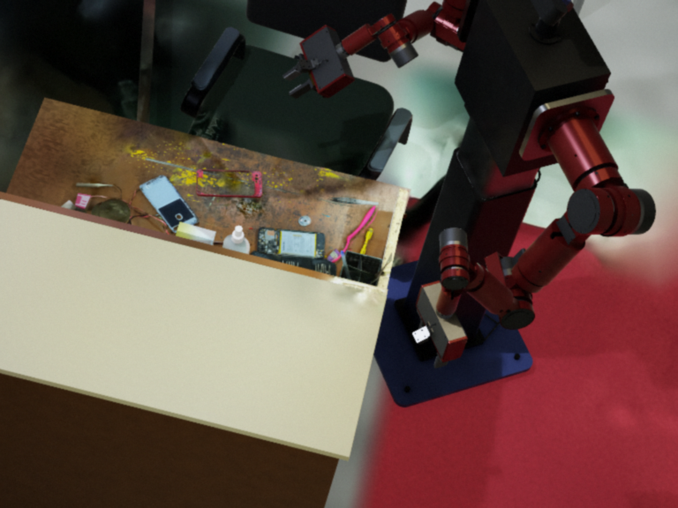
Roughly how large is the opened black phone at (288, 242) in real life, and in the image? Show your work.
True size: about 15.6 cm
Edge pixels: (257, 240), (324, 246)
Size in pixels = sqrt((324 - 257)^2 + (246 - 240)^2) = 67 px
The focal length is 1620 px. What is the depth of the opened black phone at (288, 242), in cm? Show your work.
Depth = focal length * true size / size in pixels = 1620 * 15.6 / 67 = 377.2 cm
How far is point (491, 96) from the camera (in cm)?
361.3
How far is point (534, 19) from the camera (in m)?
3.493
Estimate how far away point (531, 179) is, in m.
3.868
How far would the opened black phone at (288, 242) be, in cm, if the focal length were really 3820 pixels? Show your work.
Depth = focal length * true size / size in pixels = 3820 * 15.6 / 67 = 889.4 cm
